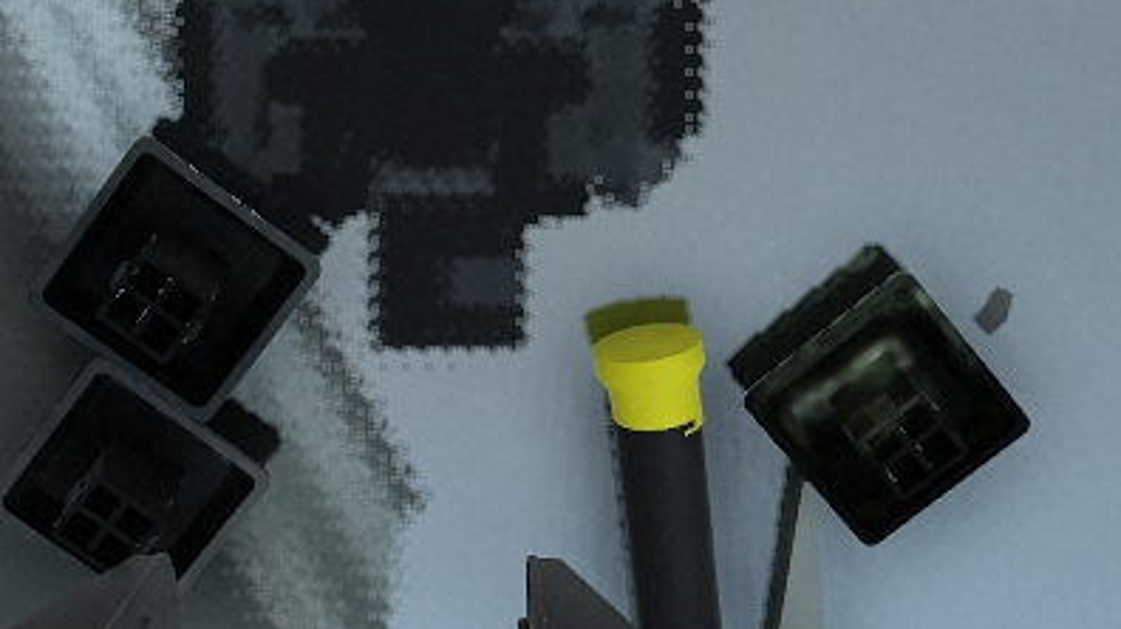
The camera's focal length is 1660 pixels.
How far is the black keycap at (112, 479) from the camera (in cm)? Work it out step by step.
True size ≈ 1.7 cm
Edges: (40, 427), (214, 552)
Apparent size = √((214 − 40)² + (552 − 427)²) = 214 px
Distance = focal length × true size / apparent size = 1660 × 1.7 / 214 = 13.2 cm
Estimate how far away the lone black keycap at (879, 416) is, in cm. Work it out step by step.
True size ≈ 1.7 cm
Edges: (804, 477), (968, 345)
Apparent size = √((968 − 804)² + (477 − 345)²) = 211 px
Distance = focal length × true size / apparent size = 1660 × 1.7 / 211 = 13.4 cm
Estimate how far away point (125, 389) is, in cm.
13.5
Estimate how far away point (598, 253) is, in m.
0.133
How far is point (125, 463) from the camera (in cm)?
13.1
